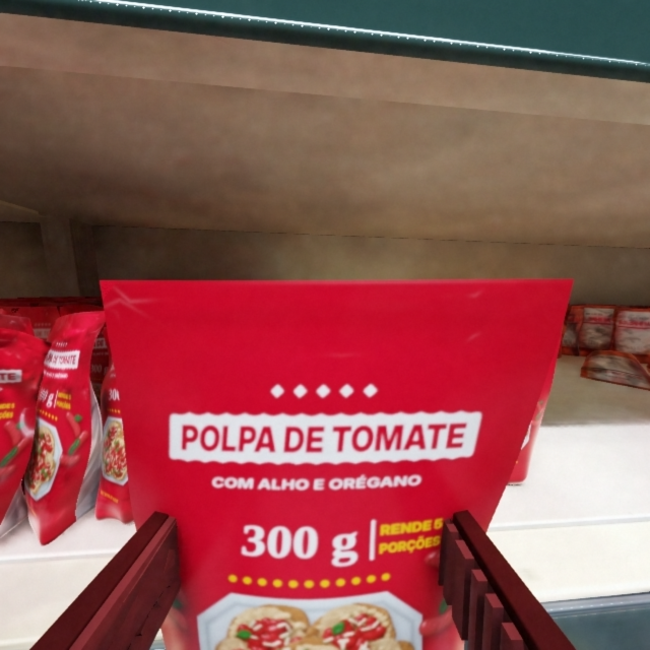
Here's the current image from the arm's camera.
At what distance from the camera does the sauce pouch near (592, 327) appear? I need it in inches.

29.9in

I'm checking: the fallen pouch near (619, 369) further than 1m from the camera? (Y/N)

N

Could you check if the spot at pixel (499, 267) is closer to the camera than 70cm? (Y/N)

N

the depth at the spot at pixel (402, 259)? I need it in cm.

81.8cm

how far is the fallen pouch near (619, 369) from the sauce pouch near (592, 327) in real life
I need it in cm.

27.9cm

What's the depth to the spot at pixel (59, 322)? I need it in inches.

8.9in

